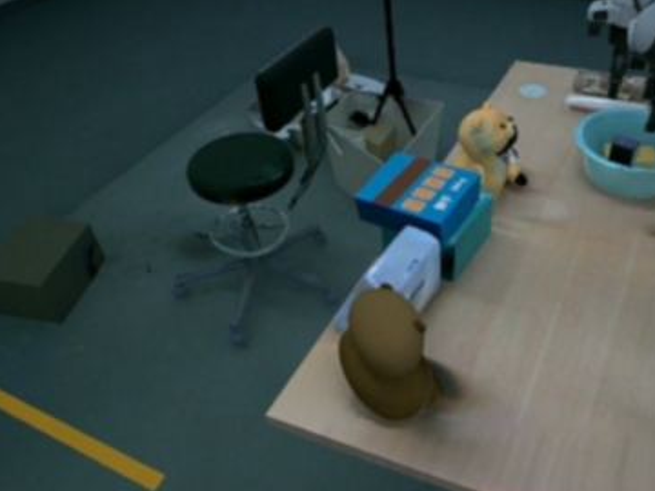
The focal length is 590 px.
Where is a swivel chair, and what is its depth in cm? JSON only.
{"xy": [242, 162], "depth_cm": 165.1}
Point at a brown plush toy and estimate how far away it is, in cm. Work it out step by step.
Location: (397, 362)
Edge pixels: (361, 292), (411, 416)
Size in the image = √((411 − 361)² + (416 − 292)²) = 134 px
Real size ≈ 17.7 cm
Depth = focal length × real size ÷ size in the image = 590 × 17.7 ÷ 134 = 77.9 cm
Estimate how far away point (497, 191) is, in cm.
108.9
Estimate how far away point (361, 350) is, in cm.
74.6
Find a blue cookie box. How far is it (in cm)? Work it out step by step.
Location: (444, 204)
Edge pixels: (370, 180), (468, 212)
Size in the image = √((468 − 370)² + (212 − 180)²) = 103 px
Real size ≈ 17.2 cm
Depth = focal length × real size ÷ size in the image = 590 × 17.2 ÷ 103 = 98.5 cm
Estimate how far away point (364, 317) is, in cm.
74.9
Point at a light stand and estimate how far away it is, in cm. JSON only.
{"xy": [395, 88], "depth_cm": 239.4}
